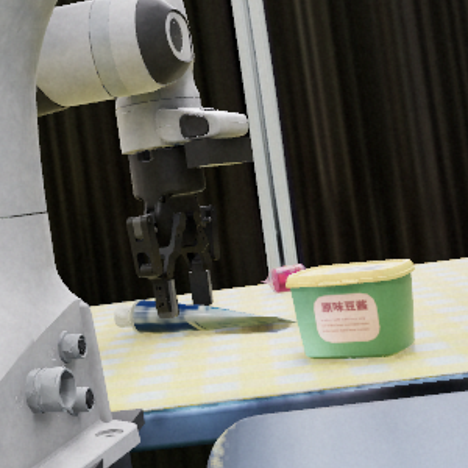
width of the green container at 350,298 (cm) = 8.8
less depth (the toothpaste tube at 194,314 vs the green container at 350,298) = green container
